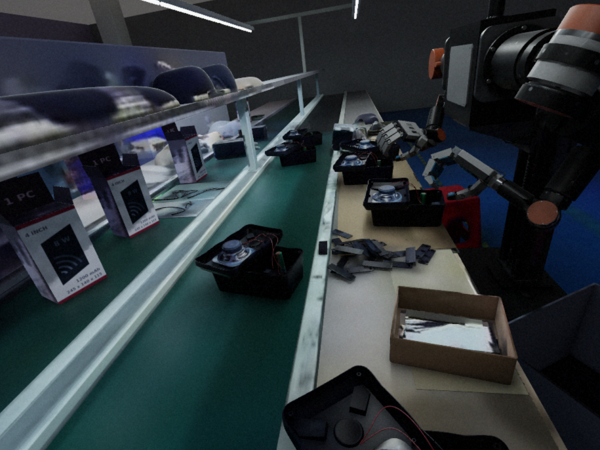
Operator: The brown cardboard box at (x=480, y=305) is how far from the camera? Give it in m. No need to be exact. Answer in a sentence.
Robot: Measured from the camera, the brown cardboard box at (x=480, y=305) is 0.7 metres away.
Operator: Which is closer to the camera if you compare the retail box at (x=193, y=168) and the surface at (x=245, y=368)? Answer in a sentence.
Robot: Comparing the retail box at (x=193, y=168) and the surface at (x=245, y=368), the smaller distance from the camera belongs to the surface at (x=245, y=368).
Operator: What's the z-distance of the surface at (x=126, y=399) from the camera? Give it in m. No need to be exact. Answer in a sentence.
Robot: The distance between the lens and the surface at (x=126, y=399) is 0.6 metres.
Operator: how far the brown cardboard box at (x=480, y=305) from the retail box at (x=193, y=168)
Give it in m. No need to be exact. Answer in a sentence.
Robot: As the crow flies, the brown cardboard box at (x=480, y=305) to the retail box at (x=193, y=168) is 1.7 metres.
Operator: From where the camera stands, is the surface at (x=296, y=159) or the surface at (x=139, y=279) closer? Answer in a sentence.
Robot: Comparing how far the surface at (x=296, y=159) and the surface at (x=139, y=279) are from the camera, the nearer is the surface at (x=139, y=279).
